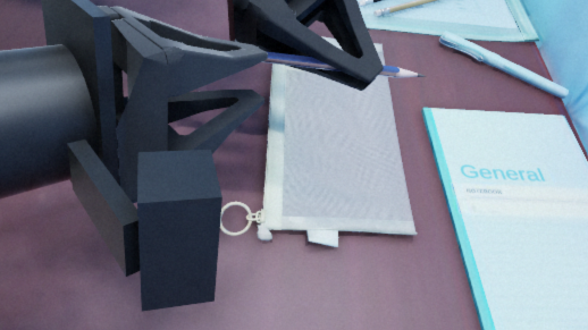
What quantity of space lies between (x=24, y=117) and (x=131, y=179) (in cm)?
5.0

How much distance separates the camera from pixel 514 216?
1.193 ft

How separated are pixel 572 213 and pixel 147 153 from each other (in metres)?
0.364

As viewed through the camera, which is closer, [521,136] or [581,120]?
[521,136]

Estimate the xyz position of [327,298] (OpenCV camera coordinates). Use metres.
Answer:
(0.022, 0.090, 0.313)

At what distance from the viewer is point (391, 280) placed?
326 millimetres

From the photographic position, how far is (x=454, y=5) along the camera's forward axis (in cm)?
52.1

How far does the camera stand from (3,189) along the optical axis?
162 millimetres

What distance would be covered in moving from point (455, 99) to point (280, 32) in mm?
243

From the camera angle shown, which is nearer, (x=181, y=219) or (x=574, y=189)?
(x=181, y=219)

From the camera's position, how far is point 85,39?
0.153 m

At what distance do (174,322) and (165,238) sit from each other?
0.622 ft

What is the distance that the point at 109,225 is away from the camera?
134 millimetres

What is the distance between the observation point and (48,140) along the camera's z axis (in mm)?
160

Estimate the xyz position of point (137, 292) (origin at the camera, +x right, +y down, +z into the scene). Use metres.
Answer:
(-0.103, 0.082, 0.299)

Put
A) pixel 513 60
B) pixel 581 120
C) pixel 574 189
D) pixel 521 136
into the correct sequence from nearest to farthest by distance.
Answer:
pixel 574 189 < pixel 521 136 < pixel 581 120 < pixel 513 60

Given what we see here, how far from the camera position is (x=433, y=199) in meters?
0.368
